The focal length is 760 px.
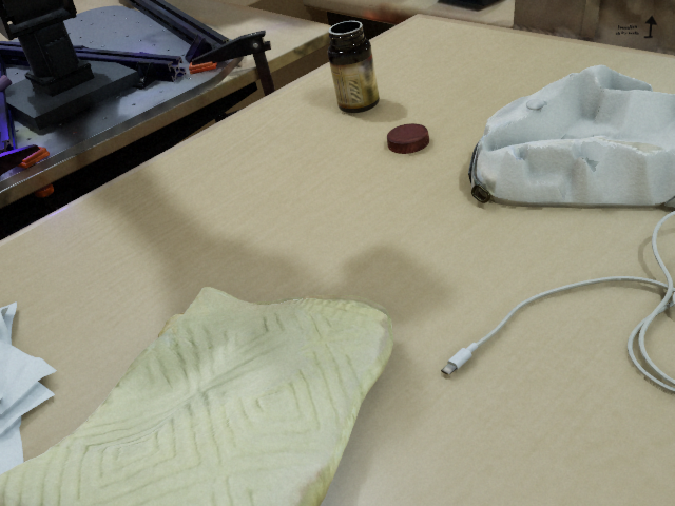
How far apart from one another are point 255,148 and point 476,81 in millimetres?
249

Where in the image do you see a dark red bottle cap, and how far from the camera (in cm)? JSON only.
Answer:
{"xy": [408, 138], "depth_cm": 72.0}

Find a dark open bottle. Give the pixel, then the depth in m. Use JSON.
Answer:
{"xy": [353, 49], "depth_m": 0.769}

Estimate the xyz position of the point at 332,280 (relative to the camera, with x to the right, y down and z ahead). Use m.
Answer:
(-0.004, 0.022, 0.584)

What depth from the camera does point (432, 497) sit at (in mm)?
415

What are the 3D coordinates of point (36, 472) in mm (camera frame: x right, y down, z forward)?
(-160, 117, 404)

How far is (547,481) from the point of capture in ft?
1.344

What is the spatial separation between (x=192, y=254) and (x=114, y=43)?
1.933 feet

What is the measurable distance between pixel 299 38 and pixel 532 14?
0.306 metres

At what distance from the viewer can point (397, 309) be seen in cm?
54.4

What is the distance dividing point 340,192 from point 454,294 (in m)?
0.183

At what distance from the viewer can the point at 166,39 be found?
1082mm

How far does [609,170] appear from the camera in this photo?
588 millimetres

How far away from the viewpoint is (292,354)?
0.462 metres

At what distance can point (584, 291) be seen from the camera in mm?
524

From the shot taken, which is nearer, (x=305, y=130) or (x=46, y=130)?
(x=305, y=130)

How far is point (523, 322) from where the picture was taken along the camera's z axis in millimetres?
511

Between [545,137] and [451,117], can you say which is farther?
[451,117]

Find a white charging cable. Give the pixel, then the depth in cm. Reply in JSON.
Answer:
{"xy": [447, 369], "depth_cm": 48.2}

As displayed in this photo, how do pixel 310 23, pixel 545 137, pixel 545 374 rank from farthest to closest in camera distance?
pixel 310 23, pixel 545 137, pixel 545 374
